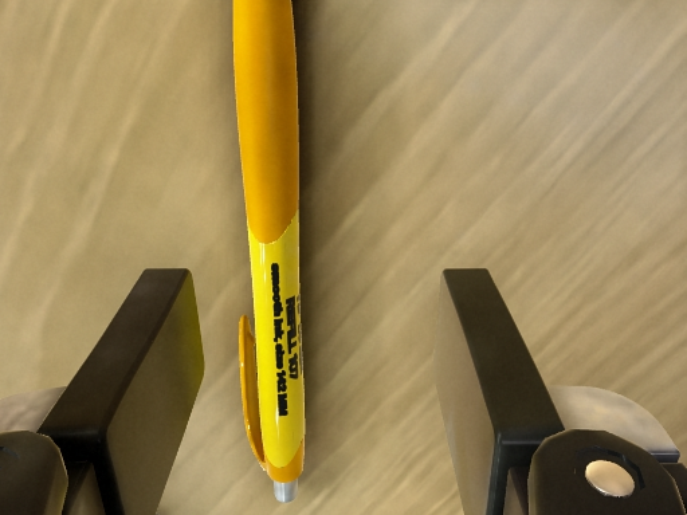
Measure how far point [322, 290] and the yellow pen seen at [265, 195] are from each other. Use a full sentence.
Point [322, 290] and the yellow pen seen at [265, 195] are 0.031 metres apart.
Guess how far the yellow pen seen at [265, 195] is from the lens. Use a full sentence.
The yellow pen seen at [265, 195] has a depth from the camera of 0.103 metres.
Which of these two is further from the camera: point [527, 144], point [320, 452]? Use a full sentence.
Depth comparison of point [527, 144] and point [320, 452]: the farther is point [320, 452].
please estimate depth for point [91, 137]
Use a full sentence.
The range from the camera to point [91, 137] is 0.109 metres.
camera to point [322, 290] distance pls
Use a full sentence.
Point [322, 290] is at a depth of 0.126 metres.
